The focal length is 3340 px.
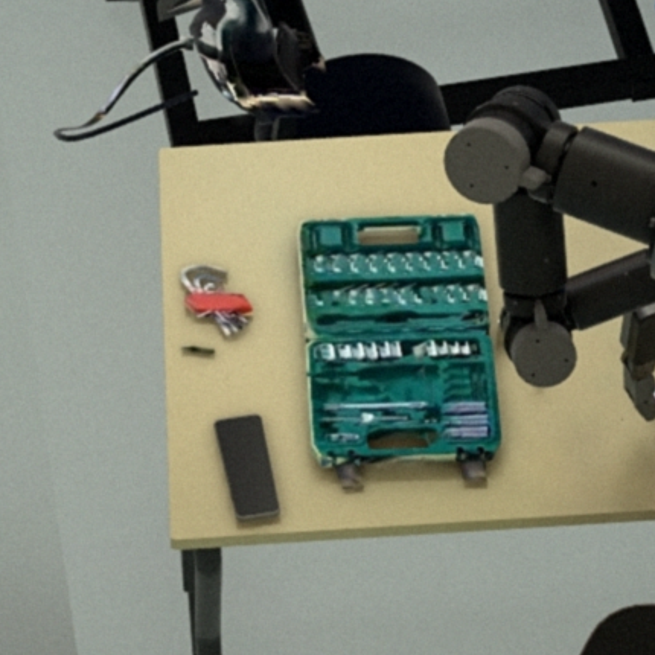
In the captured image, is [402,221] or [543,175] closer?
[543,175]

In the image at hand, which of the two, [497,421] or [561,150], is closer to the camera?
[561,150]

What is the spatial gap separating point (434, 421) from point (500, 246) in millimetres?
537

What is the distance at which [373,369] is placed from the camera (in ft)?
14.59

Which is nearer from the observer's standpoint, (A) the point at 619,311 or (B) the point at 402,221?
(A) the point at 619,311

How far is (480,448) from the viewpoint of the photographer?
436.4cm

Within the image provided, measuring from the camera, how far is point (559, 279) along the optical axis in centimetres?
390.9

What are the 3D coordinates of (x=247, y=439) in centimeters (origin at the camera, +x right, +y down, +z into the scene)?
(-10.5, 14.7, 438.1)

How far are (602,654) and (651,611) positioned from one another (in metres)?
0.10

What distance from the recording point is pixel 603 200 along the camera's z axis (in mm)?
3741

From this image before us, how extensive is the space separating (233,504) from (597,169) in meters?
0.83

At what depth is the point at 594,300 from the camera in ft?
13.07

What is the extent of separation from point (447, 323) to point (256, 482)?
1.160ft

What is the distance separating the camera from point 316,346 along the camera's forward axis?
445.9 centimetres

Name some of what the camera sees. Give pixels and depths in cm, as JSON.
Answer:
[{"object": "black phone", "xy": [249, 477], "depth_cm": 434.7}, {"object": "green open tool case", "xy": [341, 306], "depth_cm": 449.4}]

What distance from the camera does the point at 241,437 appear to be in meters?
4.38

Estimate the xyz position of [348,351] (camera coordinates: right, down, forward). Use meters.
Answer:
(0.027, 0.031, 4.448)

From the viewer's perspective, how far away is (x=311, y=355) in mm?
4447
